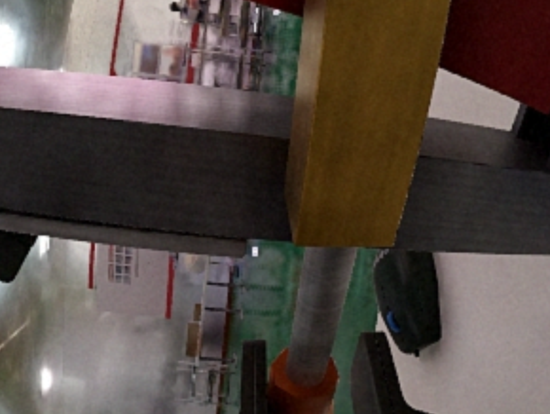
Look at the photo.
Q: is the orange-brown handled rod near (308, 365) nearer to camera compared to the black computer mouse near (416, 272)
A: Yes.
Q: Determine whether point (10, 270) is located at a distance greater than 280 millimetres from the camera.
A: No.
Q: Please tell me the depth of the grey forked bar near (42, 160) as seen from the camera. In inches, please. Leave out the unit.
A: 2.8
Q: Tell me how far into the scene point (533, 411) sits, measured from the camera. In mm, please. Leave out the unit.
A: 210
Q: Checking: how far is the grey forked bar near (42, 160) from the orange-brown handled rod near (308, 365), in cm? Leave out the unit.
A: 5.9
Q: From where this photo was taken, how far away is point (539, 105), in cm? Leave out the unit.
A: 7.2
